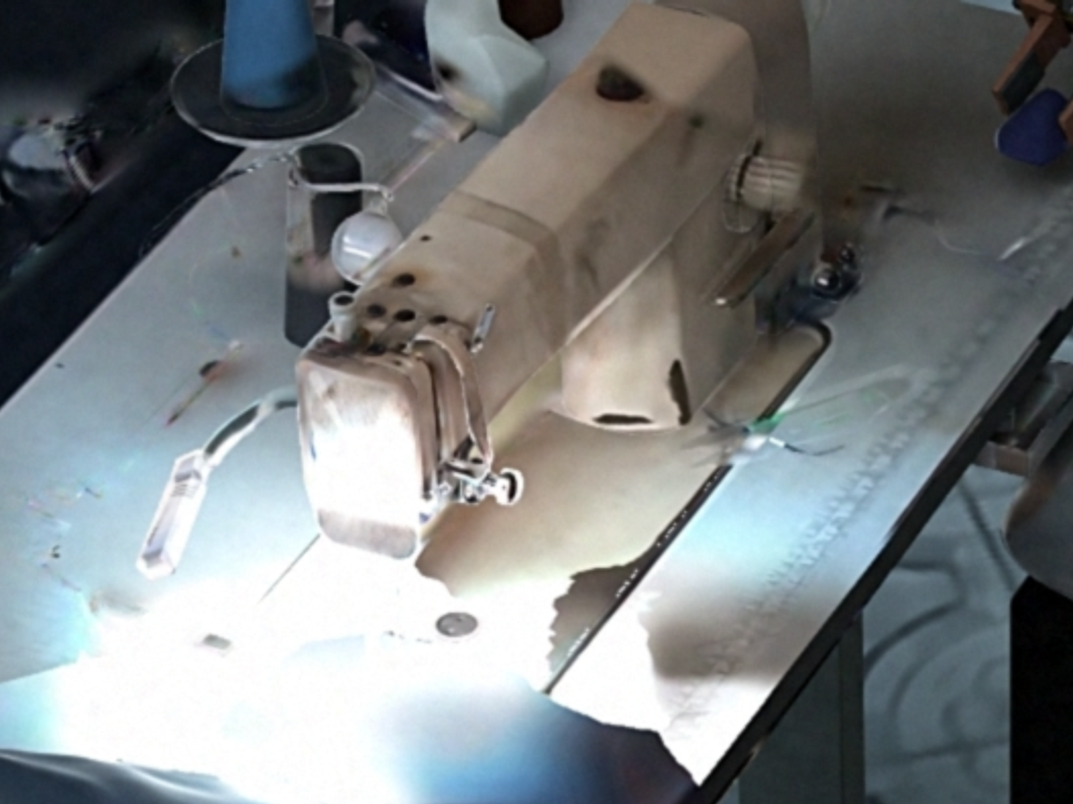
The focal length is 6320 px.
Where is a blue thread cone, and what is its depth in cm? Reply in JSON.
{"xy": [259, 49], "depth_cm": 370.0}
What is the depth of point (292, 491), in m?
3.62
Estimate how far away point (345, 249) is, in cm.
349.5
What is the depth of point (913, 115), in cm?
392.6
